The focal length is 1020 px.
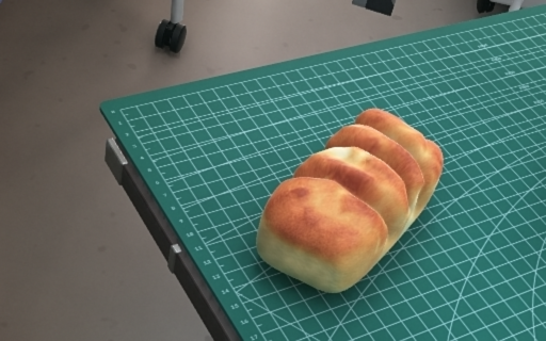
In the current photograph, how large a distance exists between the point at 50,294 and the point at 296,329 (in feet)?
3.285

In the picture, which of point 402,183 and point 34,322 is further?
point 34,322

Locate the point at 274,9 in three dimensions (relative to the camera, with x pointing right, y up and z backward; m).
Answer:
(0.003, 0.320, -2.026)

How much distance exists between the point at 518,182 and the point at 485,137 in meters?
0.039

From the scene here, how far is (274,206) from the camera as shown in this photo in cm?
49.7

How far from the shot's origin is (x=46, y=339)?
138.6cm

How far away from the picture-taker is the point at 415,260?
544 mm

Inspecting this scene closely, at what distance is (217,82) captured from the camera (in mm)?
620

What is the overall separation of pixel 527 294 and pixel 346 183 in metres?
0.118

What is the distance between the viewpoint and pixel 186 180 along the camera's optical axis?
1.825 ft

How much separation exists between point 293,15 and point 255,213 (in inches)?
59.52

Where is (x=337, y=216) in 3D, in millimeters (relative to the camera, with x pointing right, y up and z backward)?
(31, -22, -493)

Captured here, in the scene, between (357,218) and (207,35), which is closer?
(357,218)

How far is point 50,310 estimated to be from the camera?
142.0 cm

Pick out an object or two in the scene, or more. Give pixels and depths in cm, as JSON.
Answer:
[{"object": "golden brown bread", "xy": [353, 221], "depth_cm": 49.3}, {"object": "chair", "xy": [165, 34], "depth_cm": 184.3}]

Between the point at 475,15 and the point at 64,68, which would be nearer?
the point at 64,68

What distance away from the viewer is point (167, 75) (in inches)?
71.85

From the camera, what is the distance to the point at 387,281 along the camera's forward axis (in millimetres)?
530
